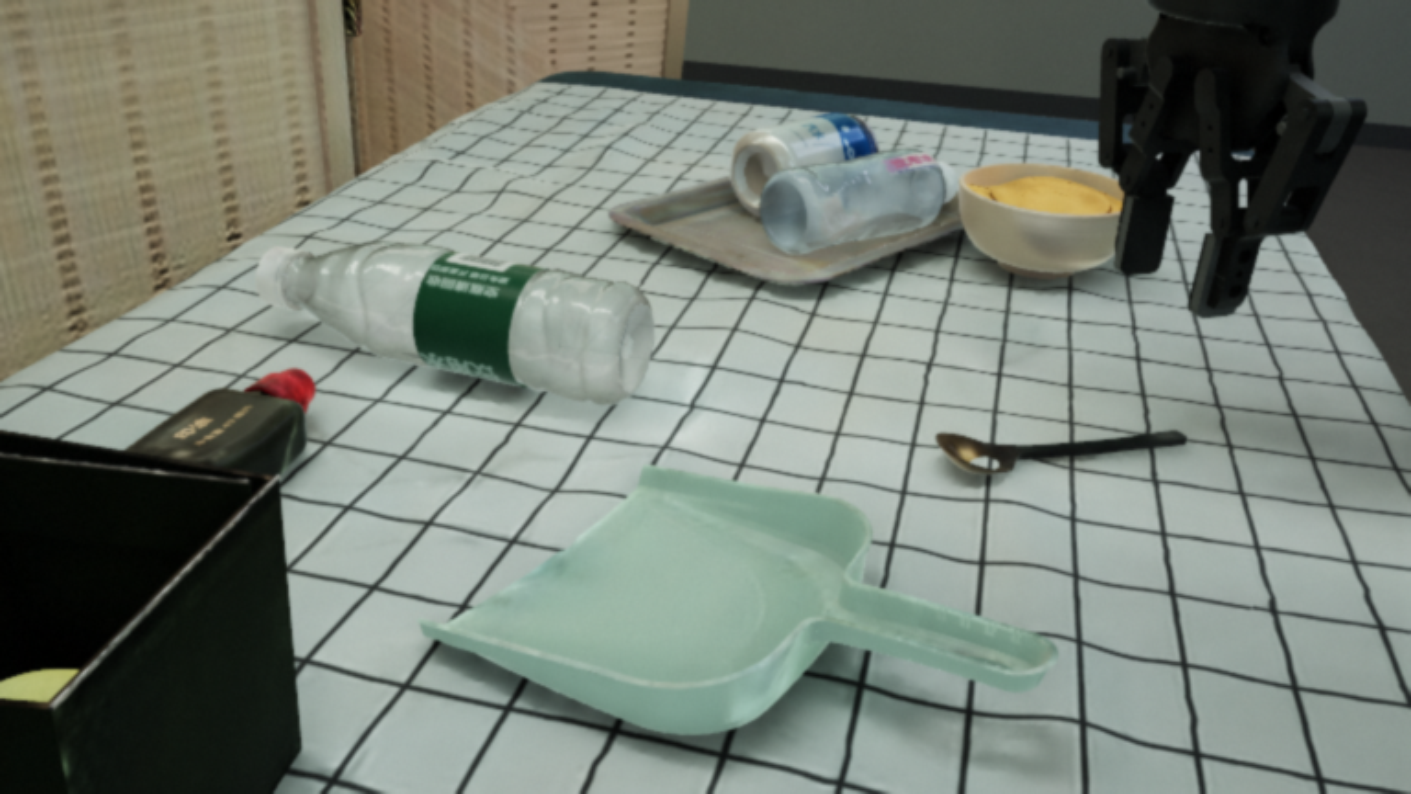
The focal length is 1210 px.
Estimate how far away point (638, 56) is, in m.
1.71
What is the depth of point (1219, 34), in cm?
49.9
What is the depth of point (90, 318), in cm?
84.5
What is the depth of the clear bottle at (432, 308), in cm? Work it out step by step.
Real span ≈ 20.3 cm
Endpoints: (281, 279), (651, 351)
Span in pixels = √((651 − 281)² + (351 − 279)²) = 377 px
Distance = focal length × real span / span in pixels = 1210 × 20.3 / 377 = 65.2 cm
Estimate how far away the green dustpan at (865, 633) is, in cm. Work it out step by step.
Real span ≈ 19.8 cm
Endpoints: (523, 576), (1052, 665)
Span in pixels = √((1052 − 523)² + (665 − 576)²) = 536 px
Distance = focal length × real span / span in pixels = 1210 × 19.8 / 536 = 44.7 cm
